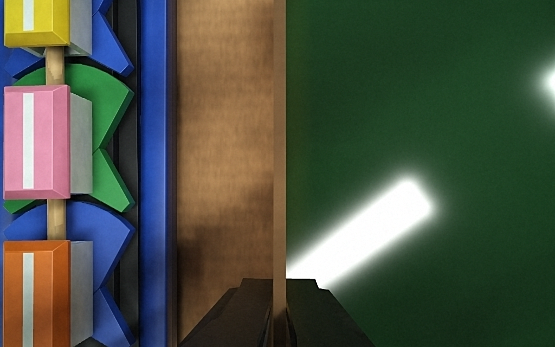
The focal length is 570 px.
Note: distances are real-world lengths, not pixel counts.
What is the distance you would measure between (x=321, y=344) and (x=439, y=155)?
0.127 m

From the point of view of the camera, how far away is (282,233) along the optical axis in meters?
0.113

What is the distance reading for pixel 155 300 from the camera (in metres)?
0.190

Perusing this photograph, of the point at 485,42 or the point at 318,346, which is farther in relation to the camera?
the point at 485,42

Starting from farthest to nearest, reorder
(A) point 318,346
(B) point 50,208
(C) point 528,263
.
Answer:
(C) point 528,263 → (B) point 50,208 → (A) point 318,346

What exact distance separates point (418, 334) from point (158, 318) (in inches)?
3.59

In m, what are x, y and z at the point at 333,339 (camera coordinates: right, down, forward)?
(0.009, 0.028, 0.095)

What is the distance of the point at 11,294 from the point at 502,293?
6.29 inches

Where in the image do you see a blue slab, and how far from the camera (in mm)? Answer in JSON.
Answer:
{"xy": [152, 49], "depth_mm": 194}

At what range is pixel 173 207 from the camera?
0.654 feet

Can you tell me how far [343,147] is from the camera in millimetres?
206

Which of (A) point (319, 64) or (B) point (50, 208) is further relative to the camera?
(A) point (319, 64)

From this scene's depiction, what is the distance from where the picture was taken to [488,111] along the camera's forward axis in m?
0.204

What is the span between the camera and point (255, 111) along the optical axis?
20.6cm

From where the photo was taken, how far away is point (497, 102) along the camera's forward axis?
8.01 inches

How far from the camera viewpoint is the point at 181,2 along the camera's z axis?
0.209 metres

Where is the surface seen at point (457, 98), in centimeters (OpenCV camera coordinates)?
(6.5, -2.7, 20.5)

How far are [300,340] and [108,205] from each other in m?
0.114
